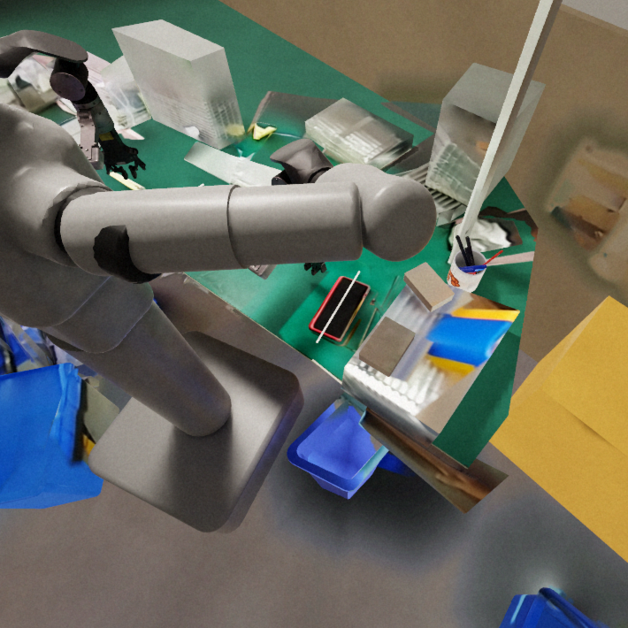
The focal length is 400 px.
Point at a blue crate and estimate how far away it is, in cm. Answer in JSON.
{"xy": [44, 458], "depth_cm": 109.7}
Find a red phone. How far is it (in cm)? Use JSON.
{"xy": [335, 324], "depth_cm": 90.6}
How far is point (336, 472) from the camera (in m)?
0.982
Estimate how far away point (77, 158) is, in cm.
46.2
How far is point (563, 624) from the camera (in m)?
1.171
